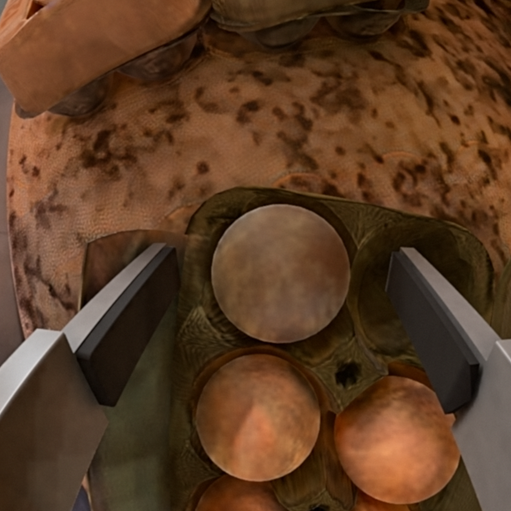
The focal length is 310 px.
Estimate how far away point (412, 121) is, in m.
0.132
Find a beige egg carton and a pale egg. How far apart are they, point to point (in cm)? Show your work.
Beige egg carton: at (85, 55), depth ≈ 8.3 cm
Pale egg: at (307, 284), depth ≈ 7.1 cm
Difference across the image ≈ 13.1 cm
Depth difference = 8.3 - 7.1 = 1.2 cm
Total distance = sqrt(difference across the image^2 + depth difference^2) = sqrt(13.1^2 + 1.2^2) = 13.2 cm
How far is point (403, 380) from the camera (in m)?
0.099
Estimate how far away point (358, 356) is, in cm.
8.2
